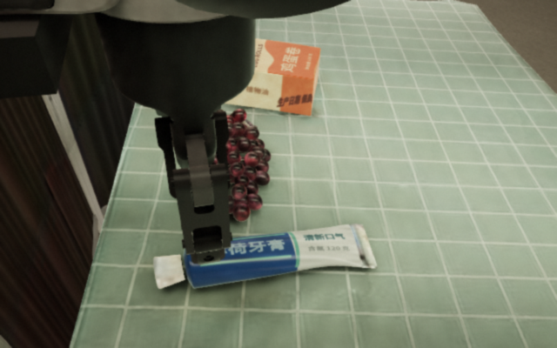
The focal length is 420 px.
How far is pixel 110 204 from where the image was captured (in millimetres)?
419

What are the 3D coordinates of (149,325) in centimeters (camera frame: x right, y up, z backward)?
(-10.3, -12.1, -33.5)

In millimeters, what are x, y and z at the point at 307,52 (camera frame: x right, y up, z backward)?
(38, 157, -545)

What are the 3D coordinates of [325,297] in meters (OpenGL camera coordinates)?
(0.041, -0.106, -0.363)

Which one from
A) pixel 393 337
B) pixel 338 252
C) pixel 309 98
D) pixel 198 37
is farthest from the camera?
pixel 309 98

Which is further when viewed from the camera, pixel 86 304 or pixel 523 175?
pixel 523 175

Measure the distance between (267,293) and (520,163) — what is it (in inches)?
13.72

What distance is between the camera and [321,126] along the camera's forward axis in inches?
20.78

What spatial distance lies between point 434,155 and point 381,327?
239mm

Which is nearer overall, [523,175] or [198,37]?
[198,37]

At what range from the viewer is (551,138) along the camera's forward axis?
539mm

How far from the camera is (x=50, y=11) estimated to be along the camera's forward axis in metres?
0.158

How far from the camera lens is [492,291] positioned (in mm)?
376

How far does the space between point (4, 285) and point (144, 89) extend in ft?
1.674

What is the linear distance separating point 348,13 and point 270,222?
505 mm

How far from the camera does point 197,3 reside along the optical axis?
0.062 m

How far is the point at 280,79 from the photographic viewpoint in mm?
509

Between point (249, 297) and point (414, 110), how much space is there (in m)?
0.349

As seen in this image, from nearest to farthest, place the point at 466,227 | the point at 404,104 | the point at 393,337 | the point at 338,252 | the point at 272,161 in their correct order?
the point at 393,337 → the point at 338,252 → the point at 466,227 → the point at 272,161 → the point at 404,104

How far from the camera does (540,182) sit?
0.481 metres

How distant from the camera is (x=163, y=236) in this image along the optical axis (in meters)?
0.397

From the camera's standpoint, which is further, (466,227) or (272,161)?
(272,161)

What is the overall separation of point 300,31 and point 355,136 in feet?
0.893
